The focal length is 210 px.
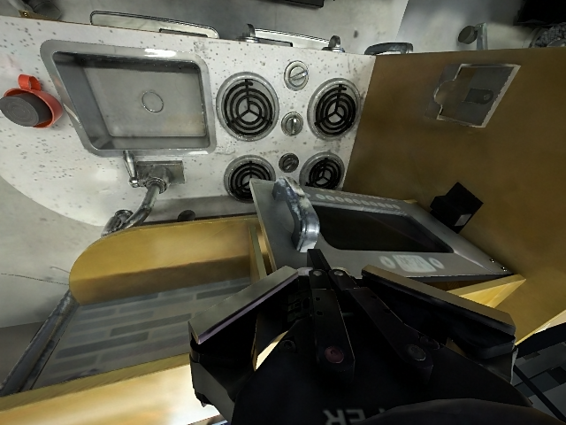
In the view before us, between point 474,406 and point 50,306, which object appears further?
point 50,306

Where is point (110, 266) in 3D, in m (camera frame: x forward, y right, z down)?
(0.297, -0.246, 0.076)

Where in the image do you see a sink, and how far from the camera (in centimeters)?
(134,113), 46.1 centimeters

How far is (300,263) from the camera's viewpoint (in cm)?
17.2

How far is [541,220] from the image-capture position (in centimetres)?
23.6

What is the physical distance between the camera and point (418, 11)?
2.983 ft

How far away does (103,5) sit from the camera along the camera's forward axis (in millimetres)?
679

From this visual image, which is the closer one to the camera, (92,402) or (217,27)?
(92,402)

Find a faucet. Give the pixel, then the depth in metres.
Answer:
(141, 212), 0.344 metres

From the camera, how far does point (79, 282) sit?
299 millimetres

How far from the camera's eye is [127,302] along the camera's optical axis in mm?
334

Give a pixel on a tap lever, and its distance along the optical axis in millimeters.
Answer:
(127, 159), 416 millimeters

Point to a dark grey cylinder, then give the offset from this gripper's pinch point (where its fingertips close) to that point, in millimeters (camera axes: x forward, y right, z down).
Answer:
(34, 114), offset (158, -407, -187)

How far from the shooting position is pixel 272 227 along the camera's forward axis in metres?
0.205

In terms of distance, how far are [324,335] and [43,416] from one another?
0.738 feet

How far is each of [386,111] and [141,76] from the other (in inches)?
20.23

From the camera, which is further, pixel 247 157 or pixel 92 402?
pixel 247 157

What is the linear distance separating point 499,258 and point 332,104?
41.1 centimetres

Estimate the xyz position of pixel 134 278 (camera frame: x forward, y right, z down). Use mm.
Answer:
(321, -228, 101)

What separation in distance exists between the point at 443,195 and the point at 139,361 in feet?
1.656

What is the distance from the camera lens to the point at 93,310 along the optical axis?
0.320 meters
